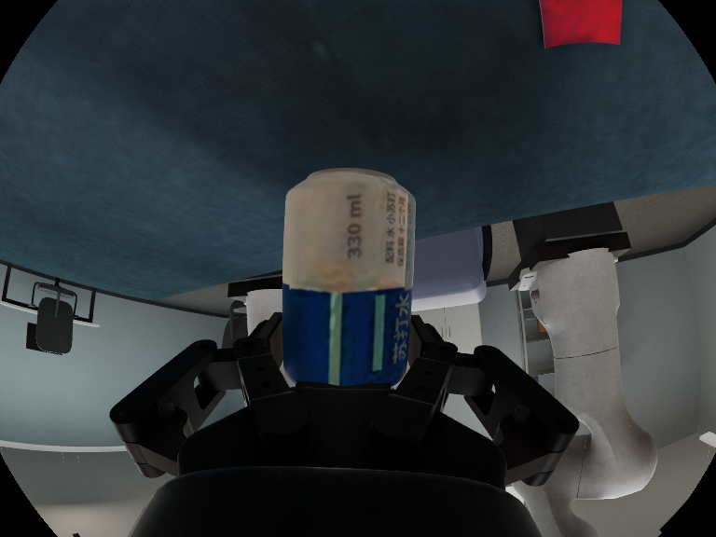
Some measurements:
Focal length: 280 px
Is pixel 417,40 more remote from the camera than pixel 494,166?
=> no
Estimate, in the real 3D scene, the distance from pixel 75,214 to pixel 392,395.
=> It's about 339 millimeters.
Estimate the distance between the camera and pixel 172,429.
=> About 59 millimeters.
How far is pixel 128,180 from me, looking through this camera?
=> 156 millimeters, roughly.
